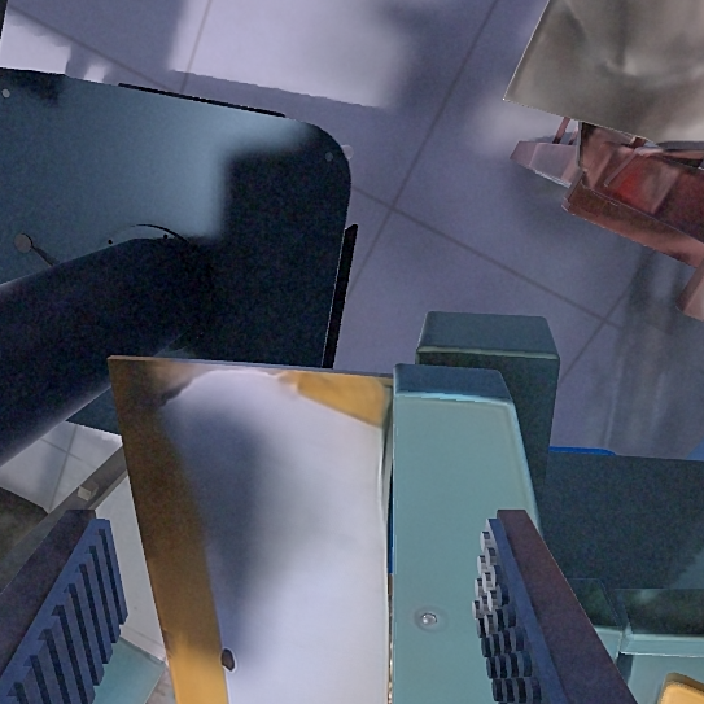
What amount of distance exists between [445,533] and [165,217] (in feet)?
2.35

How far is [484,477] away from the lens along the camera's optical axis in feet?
0.85

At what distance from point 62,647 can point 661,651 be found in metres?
0.28

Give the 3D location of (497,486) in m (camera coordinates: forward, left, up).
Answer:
(0.260, -0.061, -0.057)

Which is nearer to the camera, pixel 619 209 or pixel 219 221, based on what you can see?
pixel 619 209

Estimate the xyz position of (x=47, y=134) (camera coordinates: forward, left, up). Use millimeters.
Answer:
(854, 421, 301)

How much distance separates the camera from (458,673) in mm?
300

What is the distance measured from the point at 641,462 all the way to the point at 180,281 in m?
0.60

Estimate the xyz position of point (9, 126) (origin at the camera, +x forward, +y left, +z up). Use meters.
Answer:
(0.860, 0.477, 0.314)

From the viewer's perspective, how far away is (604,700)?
0.234 ft

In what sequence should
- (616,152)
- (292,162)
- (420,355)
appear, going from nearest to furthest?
(420,355) < (616,152) < (292,162)

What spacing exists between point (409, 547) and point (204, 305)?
67.0 centimetres

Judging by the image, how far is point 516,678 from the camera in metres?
0.08

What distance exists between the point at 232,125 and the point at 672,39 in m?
0.55

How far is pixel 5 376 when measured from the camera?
0.52 m

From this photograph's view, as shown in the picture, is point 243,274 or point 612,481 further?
point 243,274

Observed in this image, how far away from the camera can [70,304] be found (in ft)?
2.06

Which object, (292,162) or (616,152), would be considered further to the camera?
(292,162)

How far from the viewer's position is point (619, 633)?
276mm

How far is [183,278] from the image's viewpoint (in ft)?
2.76

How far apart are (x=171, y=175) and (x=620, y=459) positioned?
0.67 metres

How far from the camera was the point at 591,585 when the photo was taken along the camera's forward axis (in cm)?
30.2

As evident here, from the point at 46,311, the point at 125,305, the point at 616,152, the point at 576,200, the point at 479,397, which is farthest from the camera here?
the point at 125,305
